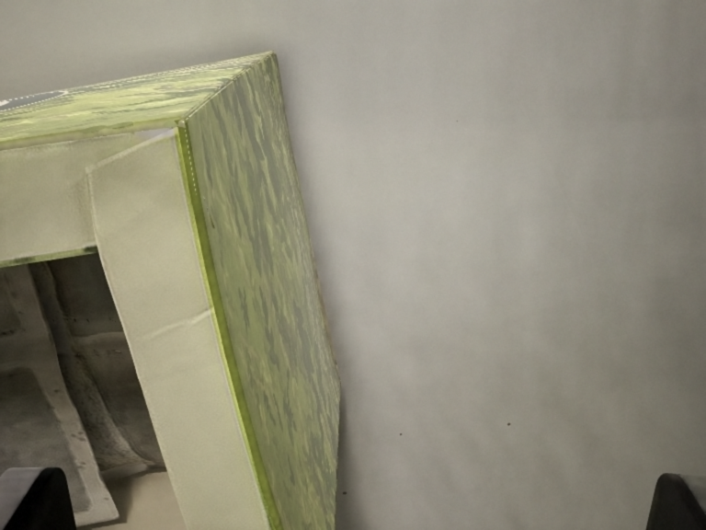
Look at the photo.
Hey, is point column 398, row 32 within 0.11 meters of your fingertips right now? No
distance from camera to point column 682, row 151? 0.249 meters
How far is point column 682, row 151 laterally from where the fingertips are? 0.115 meters to the right
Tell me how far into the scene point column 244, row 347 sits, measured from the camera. 0.149 meters
